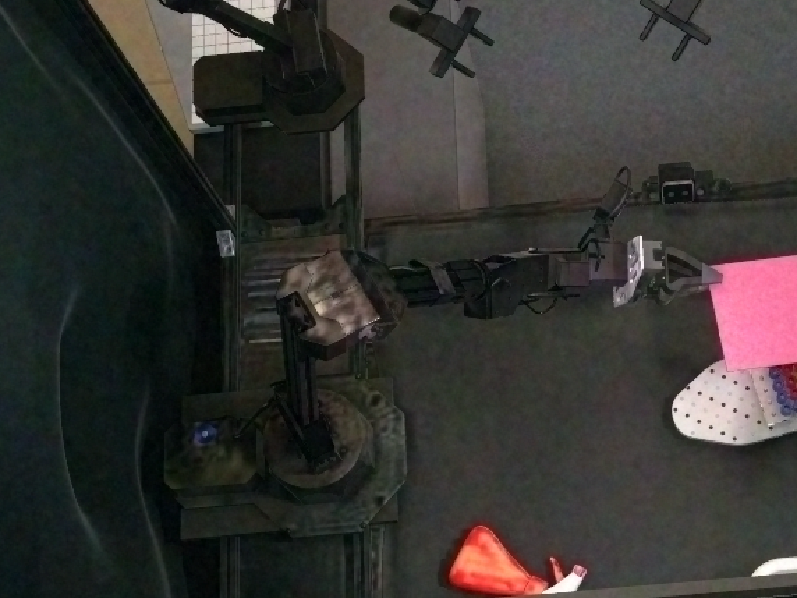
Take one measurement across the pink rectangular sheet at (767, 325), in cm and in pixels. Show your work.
Real span ≈ 12.9 cm
Edges: (759, 260), (773, 366)
Span in the image = √((773 − 759)² + (366 − 260)²) = 107 px
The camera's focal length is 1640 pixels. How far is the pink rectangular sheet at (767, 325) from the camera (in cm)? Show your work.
Depth = focal length × real span ÷ span in the image = 1640 × 12.9 ÷ 107 = 197.7 cm
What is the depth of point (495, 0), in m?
3.16
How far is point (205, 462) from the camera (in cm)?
199.7
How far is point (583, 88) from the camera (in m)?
3.07
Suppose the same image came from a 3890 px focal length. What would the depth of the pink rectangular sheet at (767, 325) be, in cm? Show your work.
Depth = focal length × real span ÷ span in the image = 3890 × 12.9 ÷ 107 = 469.0 cm
